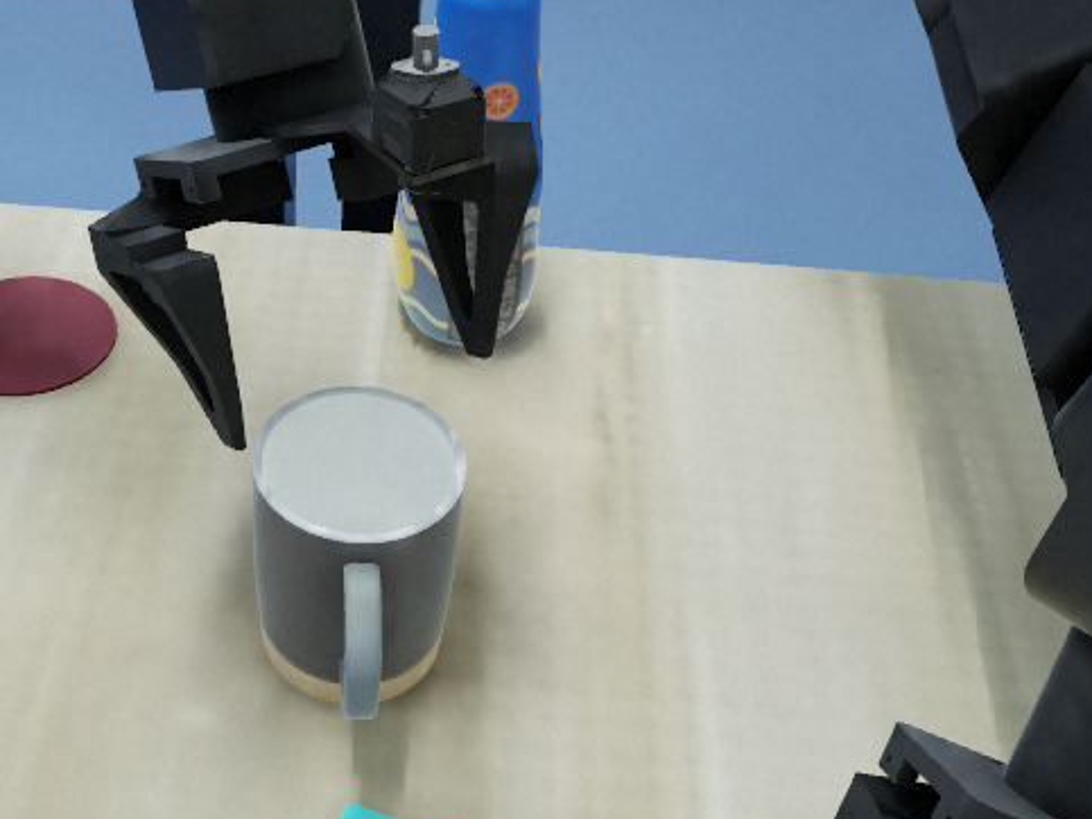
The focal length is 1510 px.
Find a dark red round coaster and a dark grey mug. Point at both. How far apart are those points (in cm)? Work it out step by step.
Dark red round coaster: pixel (10, 315), depth ≈ 76.7 cm
Dark grey mug: pixel (349, 492), depth ≈ 62.4 cm
Gap in the image plane ≈ 19.1 cm
Depth gap = 76.7 - 62.4 = 14.3 cm
Distance = √(gap in the image plane² + depth gap²) = √(19.1² + 14.3²) = 23.9 cm
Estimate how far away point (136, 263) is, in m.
0.48
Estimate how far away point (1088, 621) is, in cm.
37.9
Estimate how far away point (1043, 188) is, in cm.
50.2
